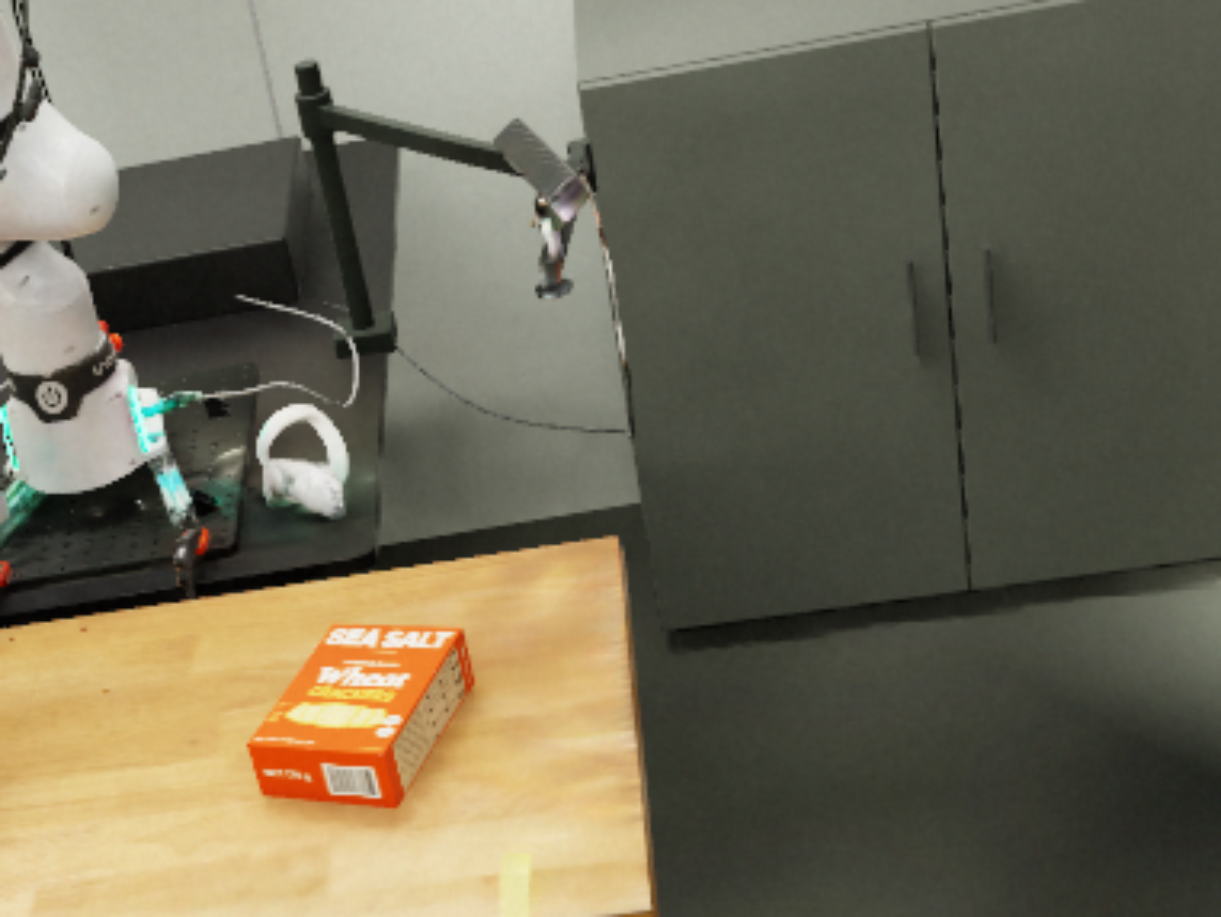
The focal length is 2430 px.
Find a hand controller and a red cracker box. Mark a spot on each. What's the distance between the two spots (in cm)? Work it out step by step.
Hand controller: at (318, 488), depth ≈ 259.7 cm
Red cracker box: at (350, 748), depth ≈ 213.4 cm
Gap in the image plane ≈ 26.7 cm
Depth gap = 259.7 - 213.4 = 46.3 cm
Distance = √(gap in the image plane² + depth gap²) = √(26.7² + 46.3²) = 53.4 cm
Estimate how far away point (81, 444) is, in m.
2.645
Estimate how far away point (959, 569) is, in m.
3.526
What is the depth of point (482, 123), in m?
3.697
